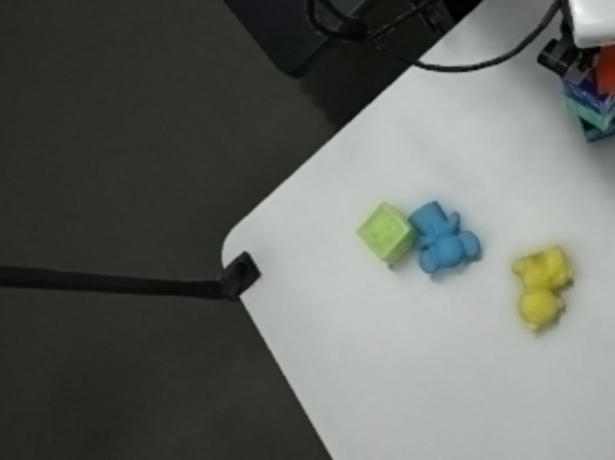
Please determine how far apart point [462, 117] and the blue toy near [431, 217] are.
14.9 centimetres.
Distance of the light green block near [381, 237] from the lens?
74.2 centimetres.
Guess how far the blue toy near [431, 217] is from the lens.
73.5 centimetres.
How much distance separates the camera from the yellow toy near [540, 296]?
65.6 centimetres.
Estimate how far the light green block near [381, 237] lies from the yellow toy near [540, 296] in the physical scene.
20.7 centimetres.
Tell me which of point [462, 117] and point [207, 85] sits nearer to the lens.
Point [462, 117].
